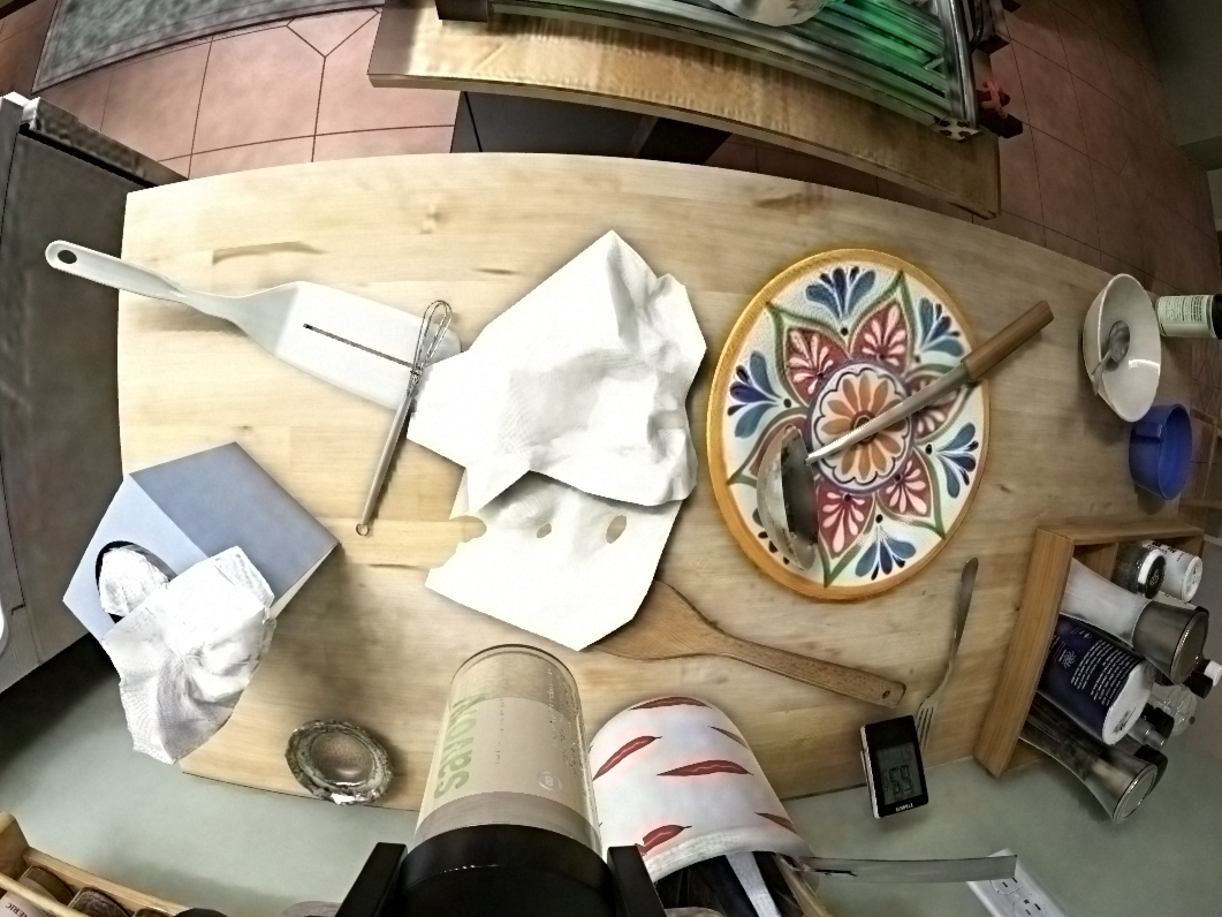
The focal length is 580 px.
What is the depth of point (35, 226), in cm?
43.7
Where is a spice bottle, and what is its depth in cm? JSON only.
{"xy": [1166, 324], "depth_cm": 35.7}
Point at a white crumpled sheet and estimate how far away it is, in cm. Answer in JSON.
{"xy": [589, 438], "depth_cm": 38.4}
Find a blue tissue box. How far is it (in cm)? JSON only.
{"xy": [214, 546], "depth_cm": 28.4}
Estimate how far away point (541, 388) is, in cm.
36.0
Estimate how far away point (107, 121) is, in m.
1.16
